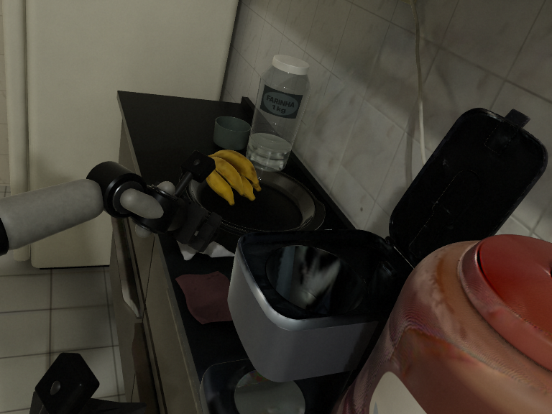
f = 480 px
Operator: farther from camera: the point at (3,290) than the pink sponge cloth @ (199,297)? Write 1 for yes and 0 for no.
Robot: 1
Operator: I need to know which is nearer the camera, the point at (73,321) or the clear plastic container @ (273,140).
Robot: The clear plastic container @ (273,140).
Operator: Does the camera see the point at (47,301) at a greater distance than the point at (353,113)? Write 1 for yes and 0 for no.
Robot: 1
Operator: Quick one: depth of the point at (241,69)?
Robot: 169.6 cm.
